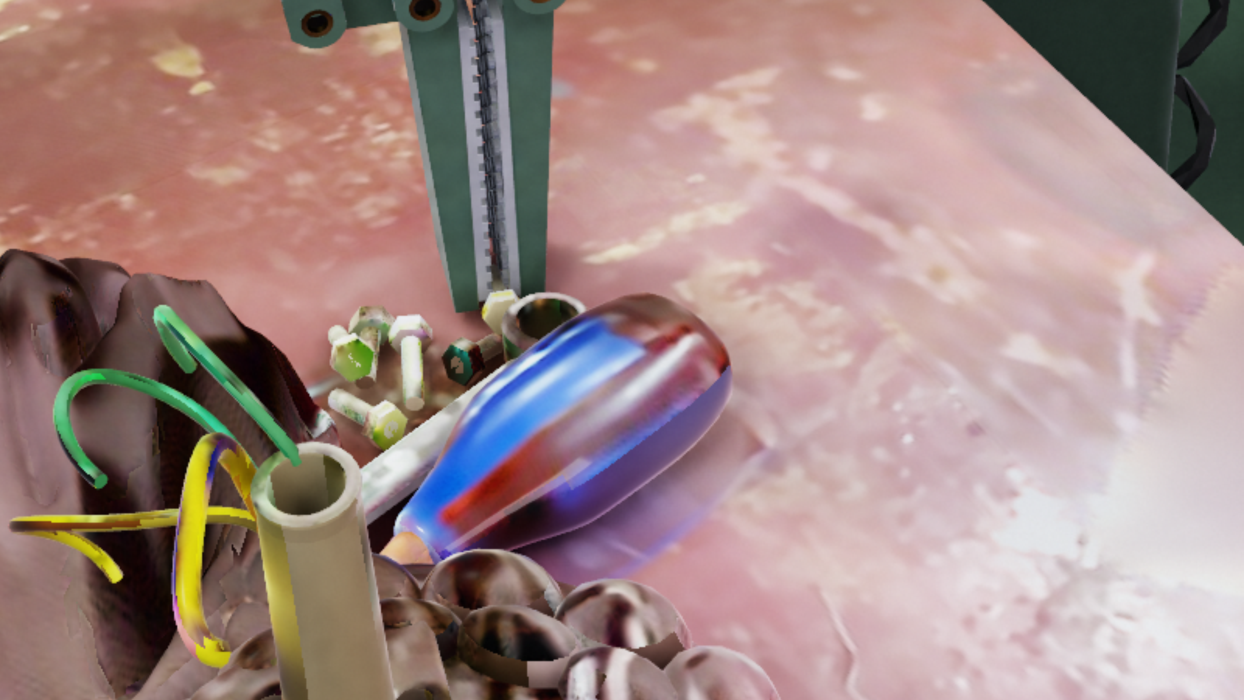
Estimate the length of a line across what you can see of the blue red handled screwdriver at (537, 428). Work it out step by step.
Real size ≈ 3.4 cm
Endpoints: (497, 374), (602, 514)
Size in pixels = sqrt((602 - 497)^2 + (514 - 374)^2) = 175 px
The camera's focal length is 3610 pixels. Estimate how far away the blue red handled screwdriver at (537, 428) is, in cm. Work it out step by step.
Distance from the camera = focal length * real size / size in pixels = 3610 * 3.4 / 175 = 70.1 cm
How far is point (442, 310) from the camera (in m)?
0.720
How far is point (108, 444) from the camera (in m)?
0.600
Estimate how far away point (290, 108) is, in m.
0.775
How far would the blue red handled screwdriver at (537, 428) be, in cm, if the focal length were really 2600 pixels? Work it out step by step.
Distance from the camera = focal length * real size / size in pixels = 2600 * 3.4 / 175 = 50.5 cm
